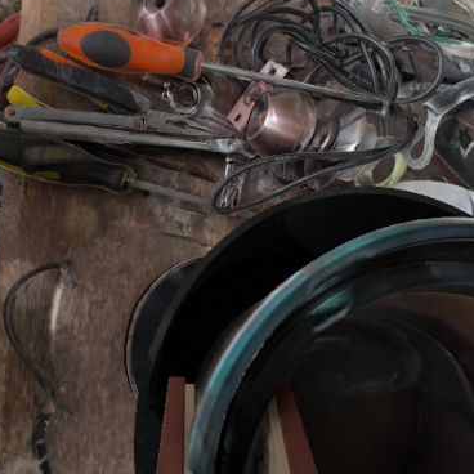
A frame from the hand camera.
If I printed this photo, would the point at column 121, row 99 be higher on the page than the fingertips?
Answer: yes
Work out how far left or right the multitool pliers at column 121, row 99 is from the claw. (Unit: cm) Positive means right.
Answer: -6.1
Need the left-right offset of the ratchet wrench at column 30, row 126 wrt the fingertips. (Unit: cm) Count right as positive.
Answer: -12.3
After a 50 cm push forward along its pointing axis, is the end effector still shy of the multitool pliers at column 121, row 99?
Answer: no
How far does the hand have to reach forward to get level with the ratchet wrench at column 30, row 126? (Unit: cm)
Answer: 26.4
